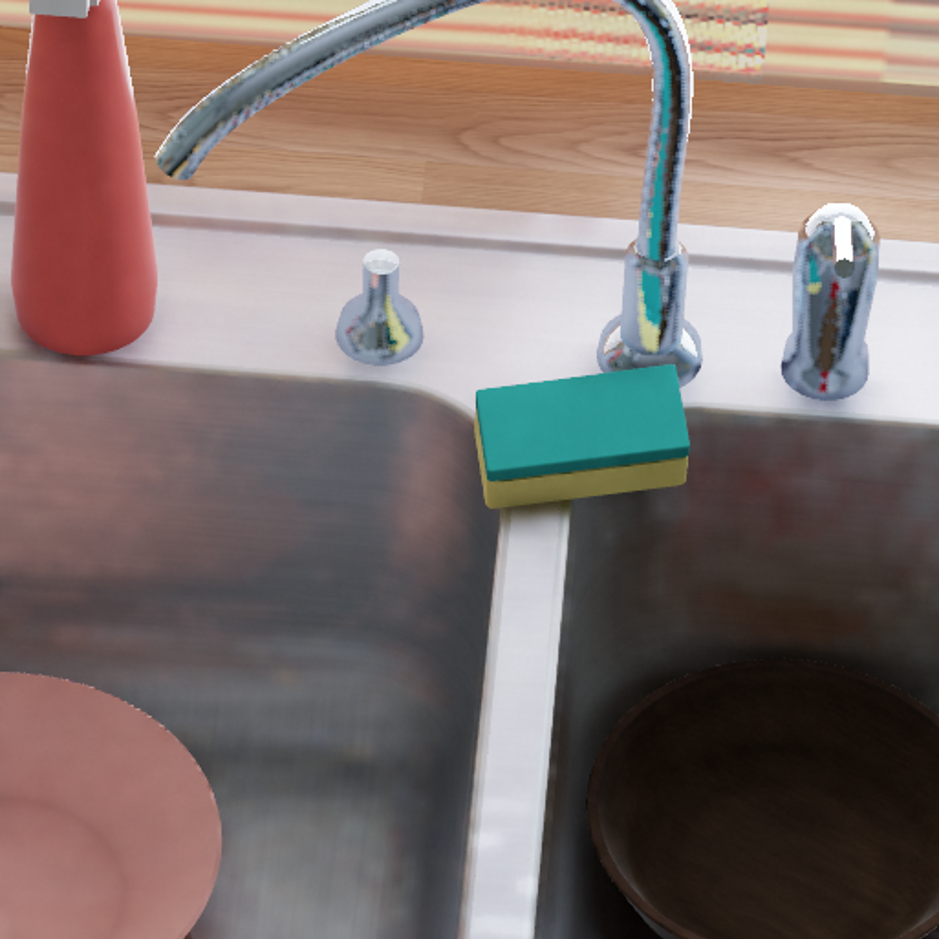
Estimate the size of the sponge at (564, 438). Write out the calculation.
Actual size ≈ 9.3 cm
Endpoints: (477, 450), (686, 423)
Size in pixels = √((686 − 477)² + (450 − 423)²) = 211 px
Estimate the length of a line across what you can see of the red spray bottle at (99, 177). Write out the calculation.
Actual size ≈ 5.5 cm
Endpoints: (18, 177), (144, 177)
Size in pixels = 144 − 18 = 126 px
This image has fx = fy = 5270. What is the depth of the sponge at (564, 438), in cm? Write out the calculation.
Depth = focal length × actual size ÷ size in pixels = 5270 × 9.3 ÷ 211 = 232.3 cm
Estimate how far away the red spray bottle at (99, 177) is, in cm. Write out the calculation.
Depth = focal length × actual size ÷ size in pixels = 5270 × 5.5 ÷ 126 = 230.0 cm
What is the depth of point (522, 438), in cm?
229.7
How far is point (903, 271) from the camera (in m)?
2.417
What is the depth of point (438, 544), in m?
2.401
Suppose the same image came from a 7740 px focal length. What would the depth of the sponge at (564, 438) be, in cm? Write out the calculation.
Depth = focal length × actual size ÷ size in pixels = 7740 × 9.3 ÷ 211 = 341.1 cm
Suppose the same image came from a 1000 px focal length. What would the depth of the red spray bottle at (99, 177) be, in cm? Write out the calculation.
Depth = focal length × actual size ÷ size in pixels = 1000 × 5.5 ÷ 126 = 43.7 cm
